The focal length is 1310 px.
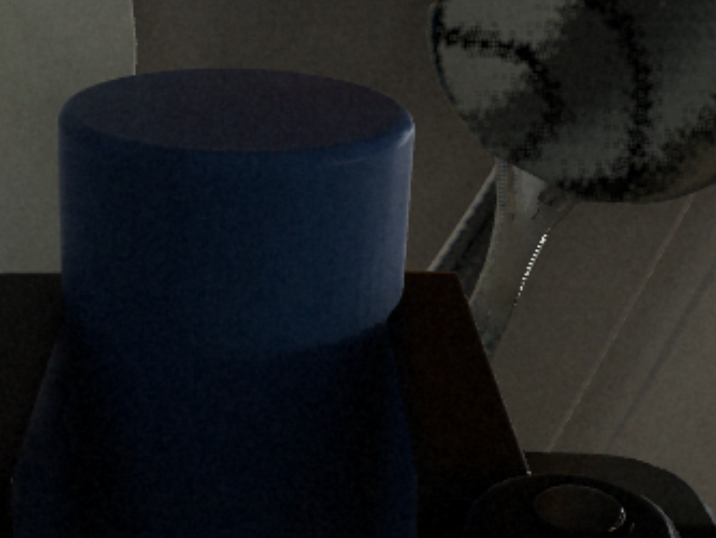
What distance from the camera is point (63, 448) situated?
102 mm

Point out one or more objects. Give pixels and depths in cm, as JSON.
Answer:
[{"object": "cake server", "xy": [654, 13], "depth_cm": 16.8}]

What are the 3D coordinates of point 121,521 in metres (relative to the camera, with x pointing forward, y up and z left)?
(0.106, -0.021, 0.019)

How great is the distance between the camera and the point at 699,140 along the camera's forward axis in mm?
176

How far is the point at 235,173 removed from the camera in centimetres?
9.3

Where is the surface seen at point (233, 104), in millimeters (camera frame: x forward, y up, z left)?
(106, 13, 10)

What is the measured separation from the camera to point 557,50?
0.549ft

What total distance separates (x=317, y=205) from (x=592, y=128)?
0.277 feet

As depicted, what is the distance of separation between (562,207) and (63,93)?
0.215 ft

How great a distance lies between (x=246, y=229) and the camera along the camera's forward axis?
0.310 ft

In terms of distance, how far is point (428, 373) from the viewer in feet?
0.314

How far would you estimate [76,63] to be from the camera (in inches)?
6.32

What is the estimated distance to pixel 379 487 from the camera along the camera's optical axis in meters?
0.111

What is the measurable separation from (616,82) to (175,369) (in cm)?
9.1
